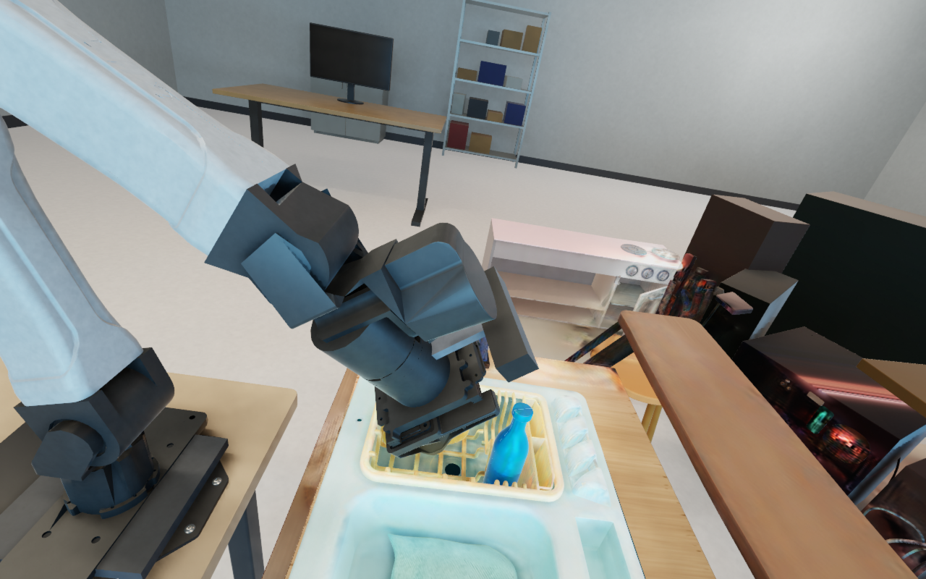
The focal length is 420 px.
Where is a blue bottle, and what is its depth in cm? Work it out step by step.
Position in the image: (506, 446)
Opposite edges: (494, 440), (528, 450)
Span in the image = √((528 - 494)² + (450 - 440)²) = 35 px
Real span ≈ 3.0 cm
Depth = focal length × real span / span in the image = 420 × 3.0 / 35 = 36.0 cm
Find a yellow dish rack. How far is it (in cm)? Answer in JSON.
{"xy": [537, 428], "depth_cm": 43.9}
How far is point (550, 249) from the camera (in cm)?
208.7
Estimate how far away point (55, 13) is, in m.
0.219
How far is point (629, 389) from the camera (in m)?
1.145
